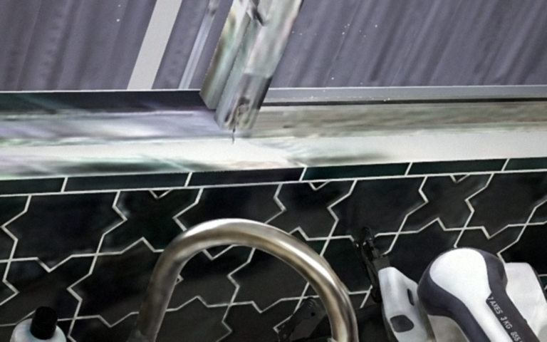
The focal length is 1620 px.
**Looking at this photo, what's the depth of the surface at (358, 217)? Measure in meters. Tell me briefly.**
About 2.03 m from the camera.

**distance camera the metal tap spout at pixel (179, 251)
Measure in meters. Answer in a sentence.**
It's 1.77 m away.

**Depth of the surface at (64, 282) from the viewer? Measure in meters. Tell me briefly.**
Approximately 1.88 m.

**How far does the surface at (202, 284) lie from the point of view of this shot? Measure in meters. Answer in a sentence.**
It's about 1.99 m away.

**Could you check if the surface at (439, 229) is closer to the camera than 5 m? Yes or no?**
Yes

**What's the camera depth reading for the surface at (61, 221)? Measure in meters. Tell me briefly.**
1.80 m, roughly.

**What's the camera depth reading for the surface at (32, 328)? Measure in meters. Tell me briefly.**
Close to 1.78 m.

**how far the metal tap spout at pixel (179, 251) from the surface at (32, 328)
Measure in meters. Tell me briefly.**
Estimated: 0.18 m.

